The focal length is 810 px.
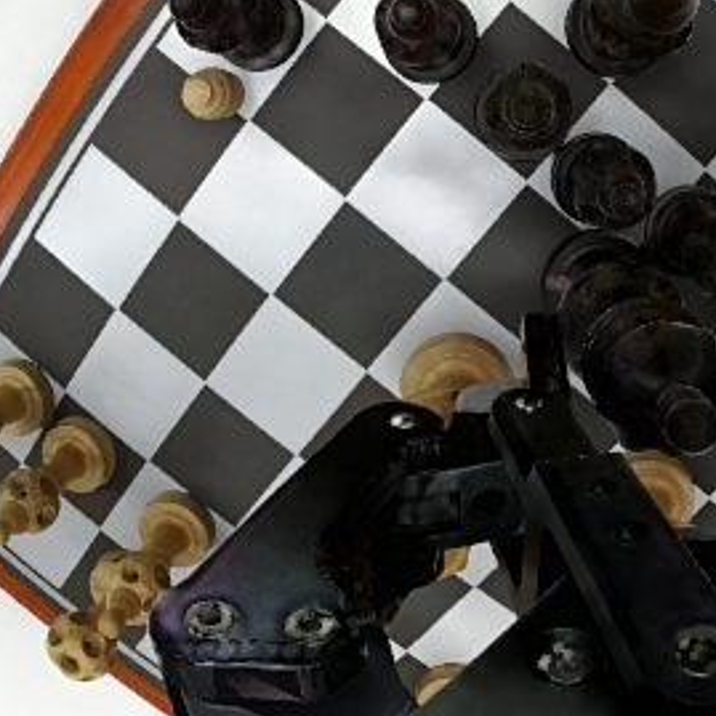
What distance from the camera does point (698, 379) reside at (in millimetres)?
137

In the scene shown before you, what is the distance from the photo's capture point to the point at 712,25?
21.0 centimetres

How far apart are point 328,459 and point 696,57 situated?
18.0 cm

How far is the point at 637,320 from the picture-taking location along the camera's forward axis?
154 millimetres

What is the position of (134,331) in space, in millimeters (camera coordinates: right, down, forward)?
(-76, -8, 268)

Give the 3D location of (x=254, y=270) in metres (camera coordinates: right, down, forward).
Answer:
(-0.033, -0.028, 0.255)

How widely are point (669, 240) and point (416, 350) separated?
0.275 feet

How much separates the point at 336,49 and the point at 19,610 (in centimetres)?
27.8

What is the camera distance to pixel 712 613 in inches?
2.82

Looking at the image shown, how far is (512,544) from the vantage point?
12.1 cm

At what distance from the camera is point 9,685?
1.172 feet

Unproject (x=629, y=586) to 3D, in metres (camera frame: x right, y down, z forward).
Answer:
(0.027, 0.023, 0.077)

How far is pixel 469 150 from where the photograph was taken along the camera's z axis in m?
0.23

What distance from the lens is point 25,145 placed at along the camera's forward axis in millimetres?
256

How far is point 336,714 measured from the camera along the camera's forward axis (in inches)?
3.01
